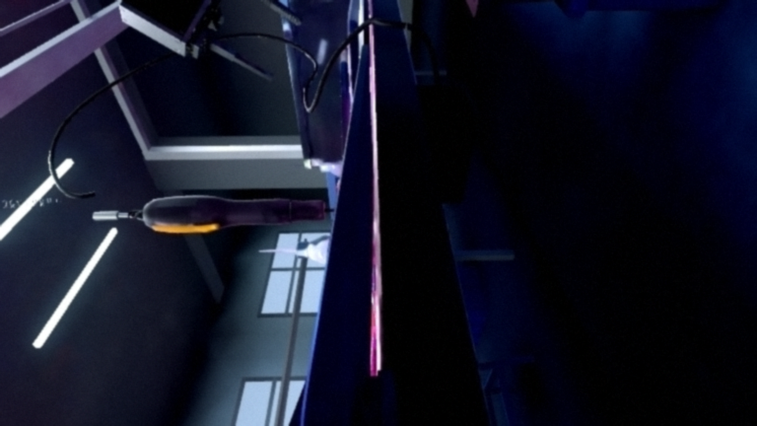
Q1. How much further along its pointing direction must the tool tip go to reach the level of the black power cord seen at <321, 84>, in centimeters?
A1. 32.3 centimeters

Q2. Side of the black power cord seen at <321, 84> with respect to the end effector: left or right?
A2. left

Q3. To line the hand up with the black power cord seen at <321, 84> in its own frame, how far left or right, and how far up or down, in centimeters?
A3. 5.1 centimeters to the left, then 12.2 centimeters up

